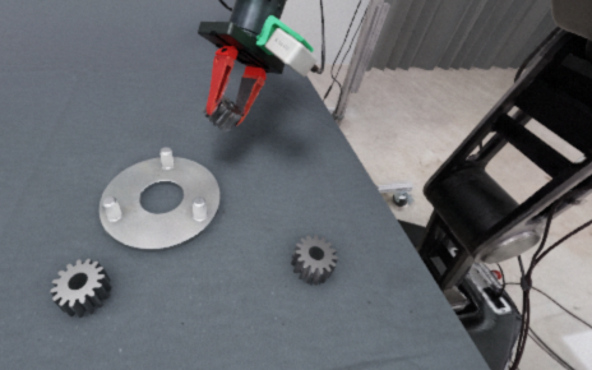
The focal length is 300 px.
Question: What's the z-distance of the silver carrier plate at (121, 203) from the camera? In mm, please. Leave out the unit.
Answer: 313

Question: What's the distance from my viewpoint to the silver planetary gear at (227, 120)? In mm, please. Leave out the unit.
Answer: 330

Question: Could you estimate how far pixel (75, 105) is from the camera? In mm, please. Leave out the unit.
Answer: 418

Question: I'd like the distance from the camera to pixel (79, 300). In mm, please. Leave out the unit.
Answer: 227

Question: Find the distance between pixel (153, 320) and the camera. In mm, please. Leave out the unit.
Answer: 255

